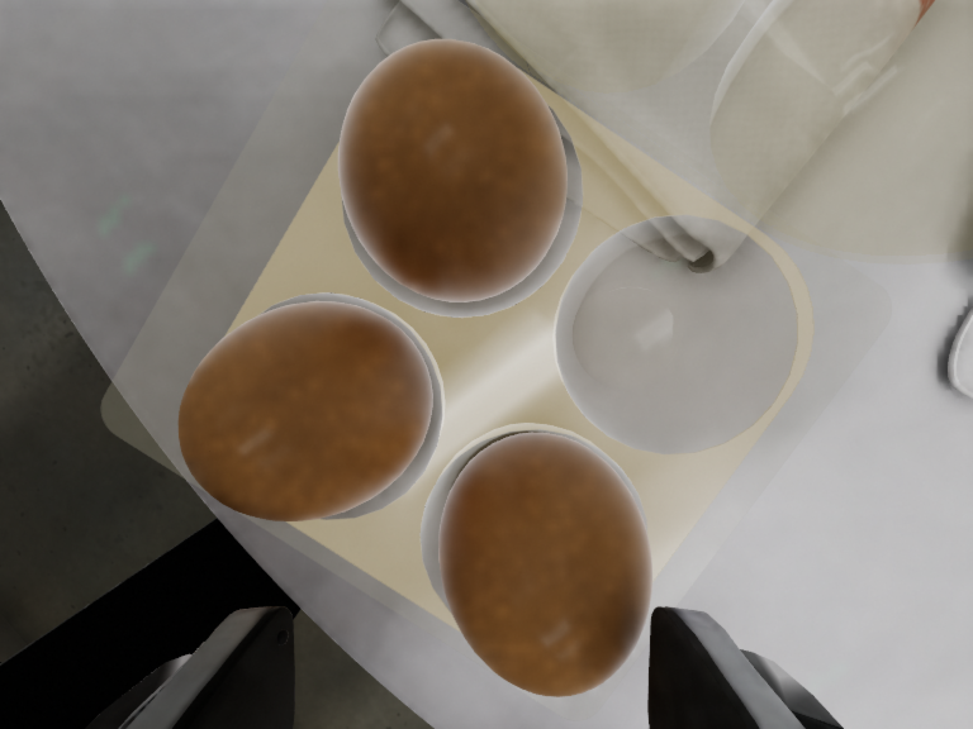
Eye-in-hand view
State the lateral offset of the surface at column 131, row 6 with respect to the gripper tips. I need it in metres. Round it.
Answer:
0.09 metres to the left.
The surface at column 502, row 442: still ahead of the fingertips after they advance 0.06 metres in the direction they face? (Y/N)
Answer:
N.
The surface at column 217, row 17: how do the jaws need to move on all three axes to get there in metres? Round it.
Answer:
0.07 metres to the left, 0.13 metres up, 0.06 metres forward.
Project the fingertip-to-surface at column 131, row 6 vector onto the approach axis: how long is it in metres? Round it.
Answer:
0.06 metres.
